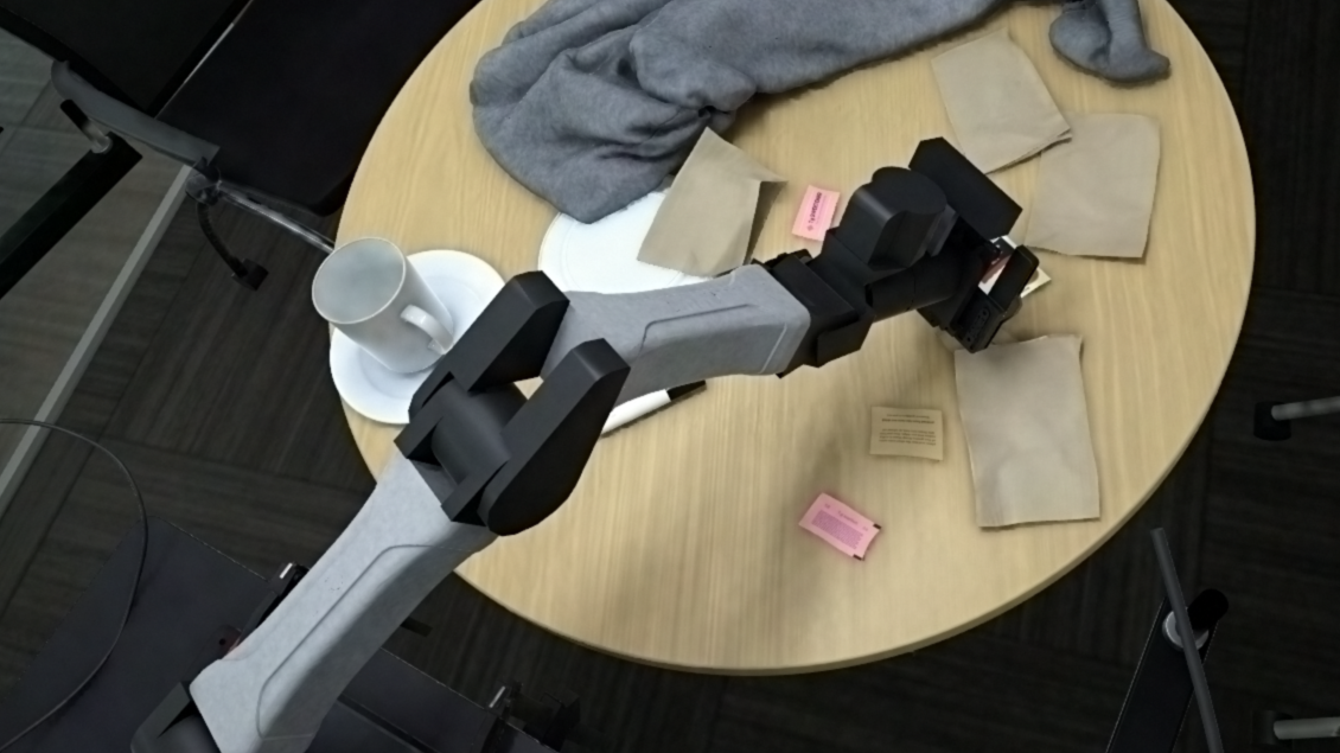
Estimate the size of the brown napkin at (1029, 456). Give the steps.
Actual size ≈ 15.8 cm
Edges: (1017, 342), (1036, 521)
Size in pixels = sqrt((1036 - 1017)^2 + (521 - 342)^2) = 180 px
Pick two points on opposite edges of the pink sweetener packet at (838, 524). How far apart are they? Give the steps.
Actual size ≈ 5.8 cm
Edges: (810, 507), (869, 543)
Size in pixels = sqrt((869 - 810)^2 + (543 - 507)^2) = 69 px
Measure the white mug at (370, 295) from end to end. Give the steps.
Actual size ≈ 13.9 cm
Edges: (335, 250), (426, 367)
Size in pixels = sqrt((426 - 335)^2 + (367 - 250)^2) = 148 px
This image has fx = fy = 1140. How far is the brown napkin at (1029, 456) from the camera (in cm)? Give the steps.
Depth = focal length * actual size / size in pixels = 1140 * 15.8 / 180 = 100.1 cm
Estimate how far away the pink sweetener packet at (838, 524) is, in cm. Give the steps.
Depth = focal length * actual size / size in pixels = 1140 * 5.8 / 69 = 95.8 cm
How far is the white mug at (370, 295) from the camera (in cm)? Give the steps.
Depth = focal length * actual size / size in pixels = 1140 * 13.9 / 148 = 107.1 cm
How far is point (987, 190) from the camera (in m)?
0.844
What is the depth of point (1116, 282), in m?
1.018
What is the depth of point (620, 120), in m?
1.094
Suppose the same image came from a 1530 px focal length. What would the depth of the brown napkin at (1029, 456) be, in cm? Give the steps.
Depth = focal length * actual size / size in pixels = 1530 * 15.8 / 180 = 134.3 cm
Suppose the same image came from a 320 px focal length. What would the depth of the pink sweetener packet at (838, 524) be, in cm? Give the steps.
Depth = focal length * actual size / size in pixels = 320 * 5.8 / 69 = 26.9 cm
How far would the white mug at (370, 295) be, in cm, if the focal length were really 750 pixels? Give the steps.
Depth = focal length * actual size / size in pixels = 750 * 13.9 / 148 = 70.4 cm
